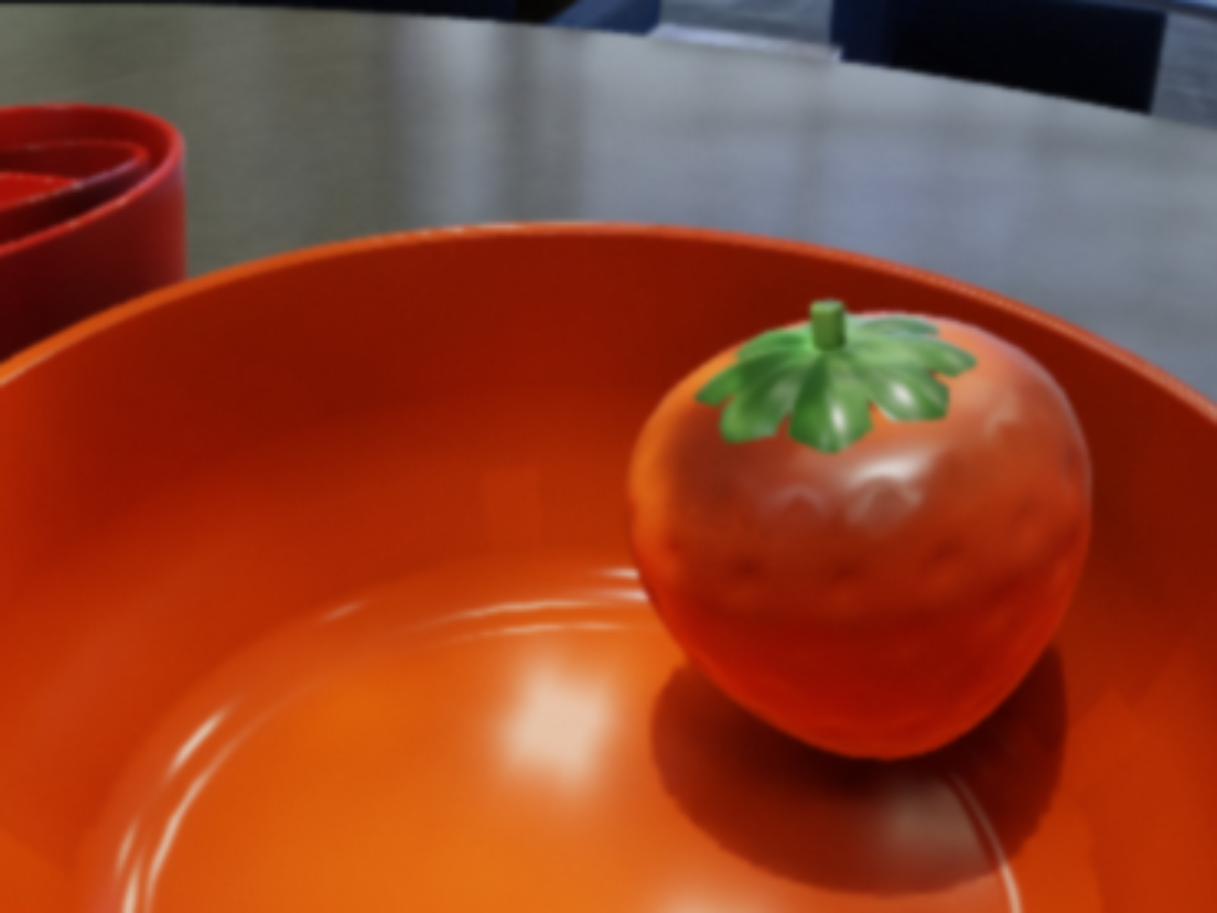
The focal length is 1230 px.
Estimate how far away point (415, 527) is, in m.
0.15
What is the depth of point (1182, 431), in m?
0.12
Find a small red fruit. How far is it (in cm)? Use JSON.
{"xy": [871, 564], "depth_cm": 9.8}
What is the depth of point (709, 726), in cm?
13.9
